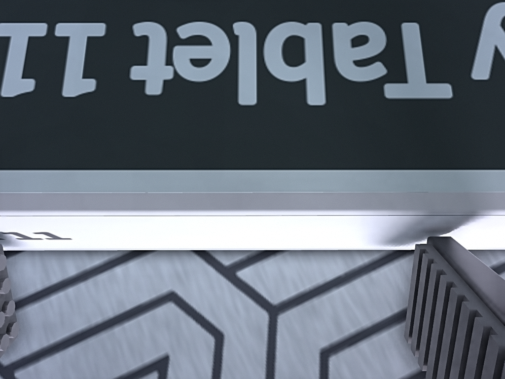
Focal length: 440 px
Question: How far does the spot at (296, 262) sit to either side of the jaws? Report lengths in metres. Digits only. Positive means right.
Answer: 0.020

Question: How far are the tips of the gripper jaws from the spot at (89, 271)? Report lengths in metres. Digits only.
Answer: 0.034

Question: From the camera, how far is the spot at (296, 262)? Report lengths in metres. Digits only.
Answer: 0.112

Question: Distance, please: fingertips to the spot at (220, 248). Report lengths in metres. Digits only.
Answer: 0.007

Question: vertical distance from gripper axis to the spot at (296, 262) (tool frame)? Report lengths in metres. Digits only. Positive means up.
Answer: -0.004

